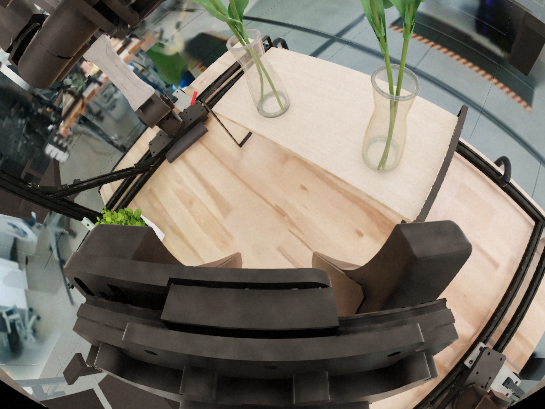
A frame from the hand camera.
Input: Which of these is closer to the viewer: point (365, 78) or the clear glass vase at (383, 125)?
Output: clear glass vase at (383, 125)
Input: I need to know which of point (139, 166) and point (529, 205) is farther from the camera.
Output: point (139, 166)
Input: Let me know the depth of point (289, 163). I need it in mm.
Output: 509
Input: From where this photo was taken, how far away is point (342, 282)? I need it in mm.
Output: 90
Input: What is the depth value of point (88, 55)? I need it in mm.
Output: 331
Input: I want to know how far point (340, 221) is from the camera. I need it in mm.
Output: 442
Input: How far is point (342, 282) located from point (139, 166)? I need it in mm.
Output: 635
